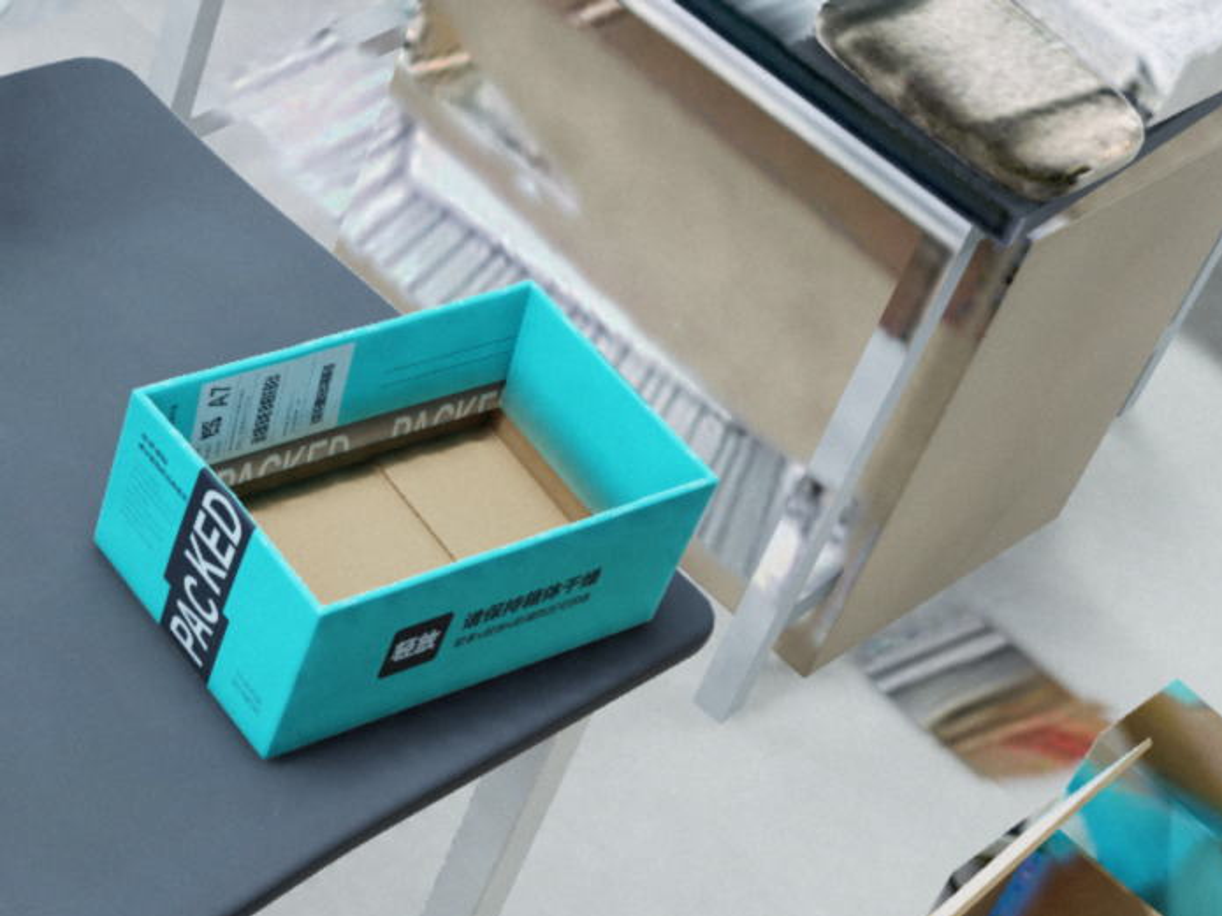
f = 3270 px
> Tell me the actual length of the turquoise shoebox at column 445, row 556.
Estimated 39 cm.
> Quick check: width of the turquoise shoebox at column 445, row 556?
Around 26 cm, I'd say.
> Find the real distance, not the image one, between the turquoise shoebox at column 445, row 556 and the brown rounded slab at column 1001, row 72.
That's roughly 94 cm.
> Estimate how far from the lens the brown rounded slab at column 1001, row 72 is.
It's 304 cm away.
